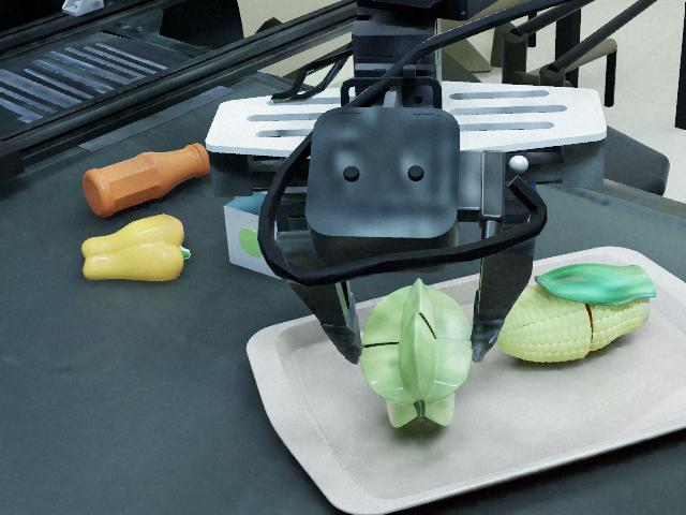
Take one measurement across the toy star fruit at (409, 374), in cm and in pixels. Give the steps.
True span ≈ 4.5 cm
Edges: (392, 424), (427, 327)
Span in the image = √((427 − 392)² + (424 − 327)²) = 103 px
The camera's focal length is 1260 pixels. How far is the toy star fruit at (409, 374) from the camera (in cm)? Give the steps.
Depth = focal length × true span / span in the image = 1260 × 4.5 / 103 = 55.0 cm
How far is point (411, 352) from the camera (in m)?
0.518
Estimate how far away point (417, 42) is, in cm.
43.2
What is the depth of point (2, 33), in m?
0.985
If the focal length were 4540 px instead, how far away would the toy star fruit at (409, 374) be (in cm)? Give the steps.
Depth = focal length × true span / span in the image = 4540 × 4.5 / 103 = 198.3 cm
